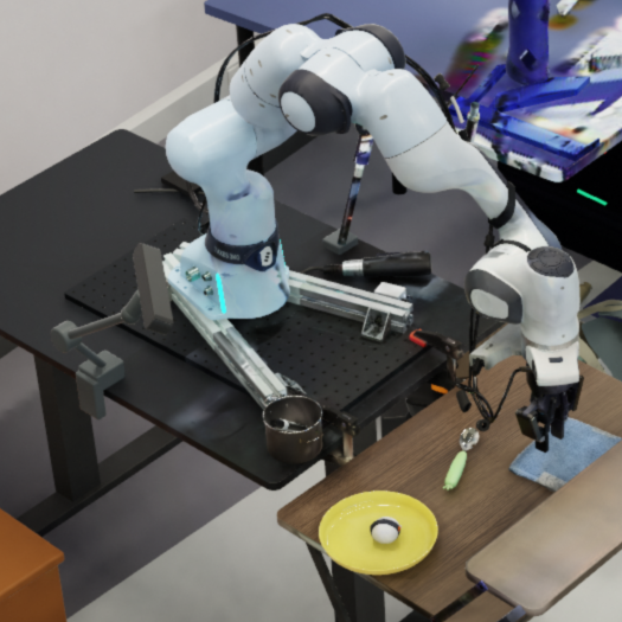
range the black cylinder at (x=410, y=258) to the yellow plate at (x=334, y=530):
0.7 metres.
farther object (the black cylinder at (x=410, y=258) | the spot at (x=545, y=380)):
The black cylinder at (x=410, y=258).
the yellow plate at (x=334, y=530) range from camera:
3.4 metres.
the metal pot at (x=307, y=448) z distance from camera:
3.5 metres.
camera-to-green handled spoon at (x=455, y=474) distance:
3.5 metres.
